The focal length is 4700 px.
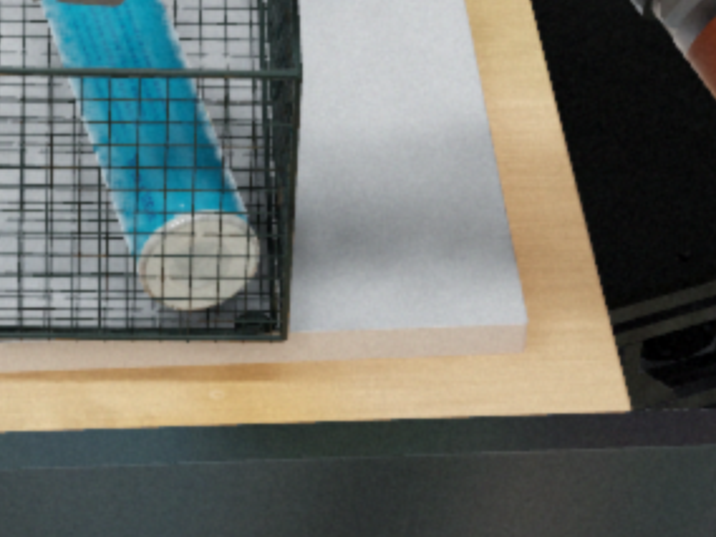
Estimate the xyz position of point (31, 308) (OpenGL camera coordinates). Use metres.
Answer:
(-0.153, -0.019, -2.198)

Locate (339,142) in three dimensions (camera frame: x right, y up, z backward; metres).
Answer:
(-0.009, 0.062, -2.318)

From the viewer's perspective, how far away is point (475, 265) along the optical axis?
2251 mm

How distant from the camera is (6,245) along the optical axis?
2246 mm

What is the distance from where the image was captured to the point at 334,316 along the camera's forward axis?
2218 mm

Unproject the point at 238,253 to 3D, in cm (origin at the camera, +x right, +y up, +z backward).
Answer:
(-5.6, 0.7, -218.6)

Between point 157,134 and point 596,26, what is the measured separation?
0.607 m

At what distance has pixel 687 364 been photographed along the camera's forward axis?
268.4 cm

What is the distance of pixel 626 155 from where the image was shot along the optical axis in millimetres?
2675

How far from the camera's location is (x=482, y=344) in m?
2.227

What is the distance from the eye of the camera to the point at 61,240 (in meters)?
2.250

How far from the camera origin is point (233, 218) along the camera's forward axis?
2.173 metres

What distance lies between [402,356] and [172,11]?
0.871ft

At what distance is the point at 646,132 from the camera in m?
2.692
